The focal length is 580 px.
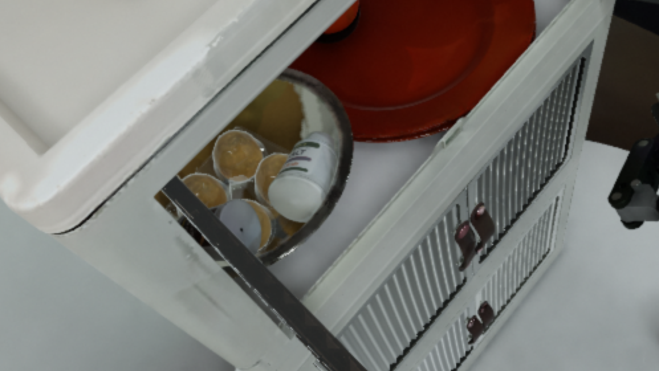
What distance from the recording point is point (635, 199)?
363 mm

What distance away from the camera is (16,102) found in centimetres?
24.7

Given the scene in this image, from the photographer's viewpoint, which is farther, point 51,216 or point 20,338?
point 20,338

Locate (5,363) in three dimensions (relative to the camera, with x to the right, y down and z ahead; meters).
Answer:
(-0.493, 0.272, 0.869)

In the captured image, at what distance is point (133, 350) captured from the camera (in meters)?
1.057

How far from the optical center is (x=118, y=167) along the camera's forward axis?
21.2 centimetres

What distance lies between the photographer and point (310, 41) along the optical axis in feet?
0.844

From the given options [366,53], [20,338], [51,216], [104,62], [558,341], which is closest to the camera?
[51,216]

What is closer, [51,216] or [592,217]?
[51,216]

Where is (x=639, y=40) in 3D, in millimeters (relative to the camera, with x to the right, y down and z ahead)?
(742, -348, 1432)

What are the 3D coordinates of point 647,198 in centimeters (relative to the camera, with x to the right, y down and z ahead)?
(18.9, 0.7, 35.9)

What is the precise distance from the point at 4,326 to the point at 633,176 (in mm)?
824

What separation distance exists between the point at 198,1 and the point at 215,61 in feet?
0.161

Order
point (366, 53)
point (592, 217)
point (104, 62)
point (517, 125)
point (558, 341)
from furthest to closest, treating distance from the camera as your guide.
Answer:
point (592, 217), point (558, 341), point (366, 53), point (517, 125), point (104, 62)

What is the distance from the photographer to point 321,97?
1.525ft

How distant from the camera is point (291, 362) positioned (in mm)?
422

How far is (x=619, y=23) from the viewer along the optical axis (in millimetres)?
1440

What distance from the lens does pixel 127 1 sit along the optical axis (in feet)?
0.872

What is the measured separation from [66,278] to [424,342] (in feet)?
1.734

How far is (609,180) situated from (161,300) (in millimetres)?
944

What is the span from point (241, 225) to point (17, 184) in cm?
21.7

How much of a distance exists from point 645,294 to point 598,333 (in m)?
0.095

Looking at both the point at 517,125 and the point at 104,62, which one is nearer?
the point at 104,62
